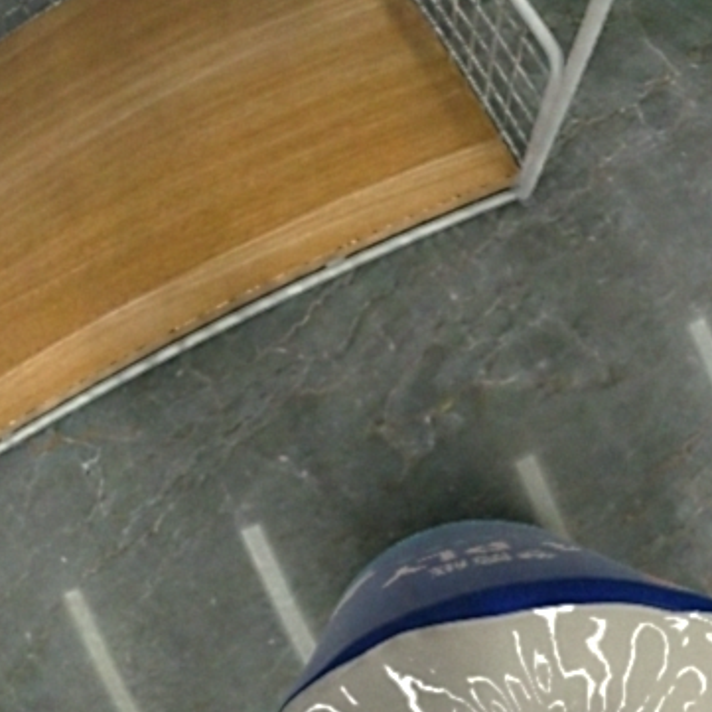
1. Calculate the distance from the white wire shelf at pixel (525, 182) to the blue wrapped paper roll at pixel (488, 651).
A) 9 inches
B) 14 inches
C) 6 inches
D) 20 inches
C
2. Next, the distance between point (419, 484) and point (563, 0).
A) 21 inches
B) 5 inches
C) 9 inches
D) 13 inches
C
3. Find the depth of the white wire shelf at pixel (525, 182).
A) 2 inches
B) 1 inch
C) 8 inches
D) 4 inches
C
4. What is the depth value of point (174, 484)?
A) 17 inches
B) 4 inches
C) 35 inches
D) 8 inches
D
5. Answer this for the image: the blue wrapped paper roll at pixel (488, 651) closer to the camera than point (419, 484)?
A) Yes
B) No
A
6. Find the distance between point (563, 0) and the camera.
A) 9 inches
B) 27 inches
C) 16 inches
A
